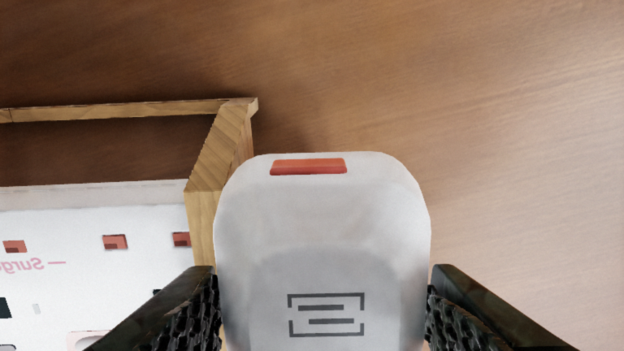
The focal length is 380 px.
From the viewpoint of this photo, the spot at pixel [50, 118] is 163mm away.
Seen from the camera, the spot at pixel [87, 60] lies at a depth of 161mm.
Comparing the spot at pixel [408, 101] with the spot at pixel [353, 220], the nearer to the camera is the spot at pixel [353, 220].
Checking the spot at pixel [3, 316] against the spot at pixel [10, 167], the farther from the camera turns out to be the spot at pixel [10, 167].
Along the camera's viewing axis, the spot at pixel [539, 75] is 163mm out.
